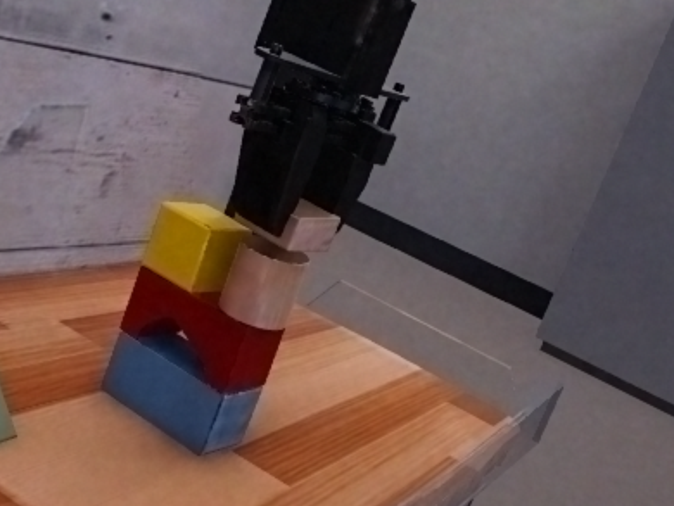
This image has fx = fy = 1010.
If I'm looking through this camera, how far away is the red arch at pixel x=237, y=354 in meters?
0.404 m
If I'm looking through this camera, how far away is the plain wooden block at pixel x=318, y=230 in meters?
0.403 m
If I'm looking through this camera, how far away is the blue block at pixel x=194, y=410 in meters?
0.415 m
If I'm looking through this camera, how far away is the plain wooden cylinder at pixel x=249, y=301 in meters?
0.402 m
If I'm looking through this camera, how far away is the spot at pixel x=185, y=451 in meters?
0.416 m
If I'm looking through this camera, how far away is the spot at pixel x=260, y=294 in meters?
0.401 m
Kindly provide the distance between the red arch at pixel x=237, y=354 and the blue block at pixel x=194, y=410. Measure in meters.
0.032 m
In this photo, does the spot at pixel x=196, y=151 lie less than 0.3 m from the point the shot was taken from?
no
